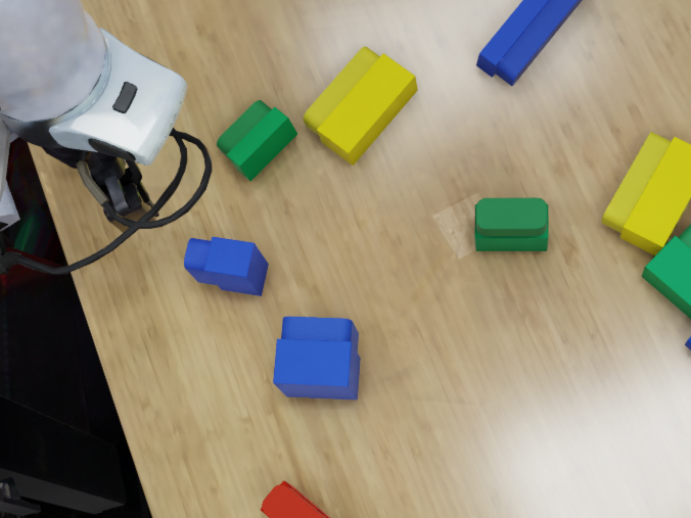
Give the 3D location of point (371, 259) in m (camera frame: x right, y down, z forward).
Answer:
(0.024, 0.000, 1.070)

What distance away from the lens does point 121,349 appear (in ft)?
3.531

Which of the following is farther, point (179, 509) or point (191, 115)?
point (191, 115)

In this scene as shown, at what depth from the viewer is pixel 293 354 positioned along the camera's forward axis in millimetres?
988

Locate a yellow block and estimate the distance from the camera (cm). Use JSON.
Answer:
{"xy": [663, 192], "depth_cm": 101.8}

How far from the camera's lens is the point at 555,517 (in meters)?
0.981

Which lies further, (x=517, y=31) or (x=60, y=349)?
(x=60, y=349)

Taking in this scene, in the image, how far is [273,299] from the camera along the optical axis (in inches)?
42.16

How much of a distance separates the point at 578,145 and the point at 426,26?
187 millimetres

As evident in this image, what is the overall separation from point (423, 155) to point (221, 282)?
0.219 meters

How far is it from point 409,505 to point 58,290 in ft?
3.581

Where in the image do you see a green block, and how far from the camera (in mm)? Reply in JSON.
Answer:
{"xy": [520, 228], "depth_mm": 998}

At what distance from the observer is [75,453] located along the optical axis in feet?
5.323

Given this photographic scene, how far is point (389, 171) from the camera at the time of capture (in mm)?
1092

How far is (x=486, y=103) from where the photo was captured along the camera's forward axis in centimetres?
109.9

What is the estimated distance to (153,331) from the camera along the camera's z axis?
1077mm

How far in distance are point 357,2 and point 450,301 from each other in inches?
12.25

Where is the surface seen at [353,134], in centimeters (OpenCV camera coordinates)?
(0.7, -11.2, 107.3)

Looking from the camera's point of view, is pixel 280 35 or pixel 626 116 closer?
pixel 626 116
